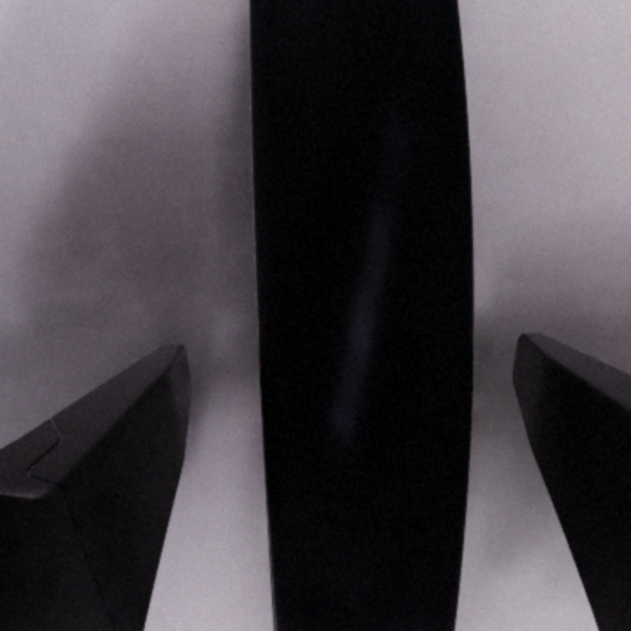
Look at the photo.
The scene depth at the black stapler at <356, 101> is 7.9 cm.
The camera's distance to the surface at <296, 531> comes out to 8.8 cm.
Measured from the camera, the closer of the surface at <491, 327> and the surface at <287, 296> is the surface at <287, 296>.
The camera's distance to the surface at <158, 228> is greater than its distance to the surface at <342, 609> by 4.2 cm.
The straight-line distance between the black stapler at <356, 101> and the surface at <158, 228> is 6.8 cm.
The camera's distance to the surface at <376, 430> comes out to 8.4 cm.
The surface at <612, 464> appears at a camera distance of 7.8 cm.
